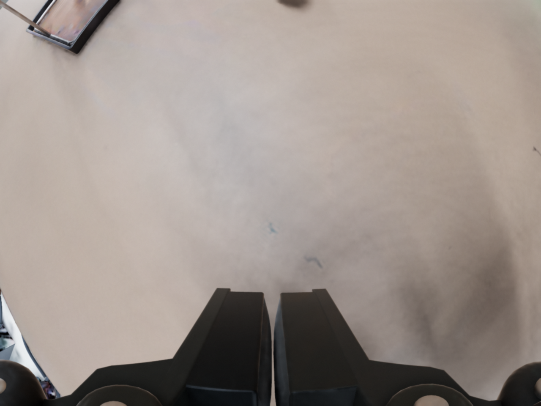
[INFO] the rectangular rack @ [75, 28] camera range: 6.4 inches.
[INFO] distance from camera to the surface at [457, 1]: 6.4 inches.
[INFO] the surface at [277, 153] range from camera: 6.5 inches.
[INFO] camera-to-surface at [79, 328] distance: 6.6 inches.
[INFO] depth at the surface at [285, 101]: 6.5 inches.
[INFO] the rectangular rack @ [75, 28] distance from the surface at [277, 153]: 9.7 inches.
[INFO] camera-to-surface at [457, 272] distance: 6.4 inches.
